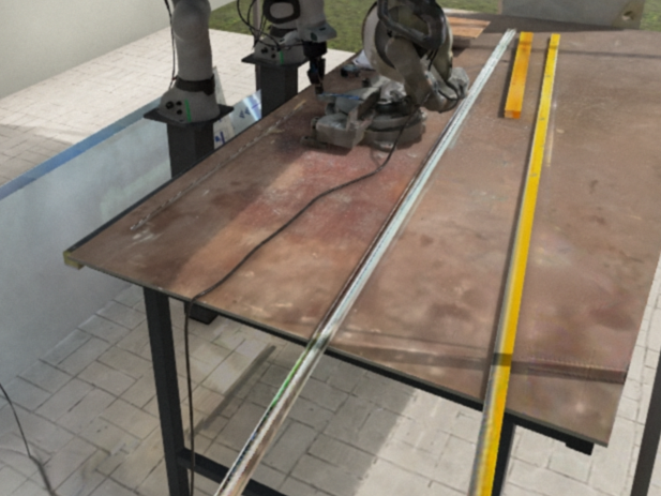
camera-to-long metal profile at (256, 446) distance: 4 feet
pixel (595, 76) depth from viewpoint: 9 feet
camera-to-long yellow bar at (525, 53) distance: 9 feet
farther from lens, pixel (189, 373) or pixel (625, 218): Pixel (625, 218)
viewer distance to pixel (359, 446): 8 feet
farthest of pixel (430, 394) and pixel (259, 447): Pixel (430, 394)
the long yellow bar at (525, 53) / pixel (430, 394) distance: 4 feet
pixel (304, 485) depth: 7 feet
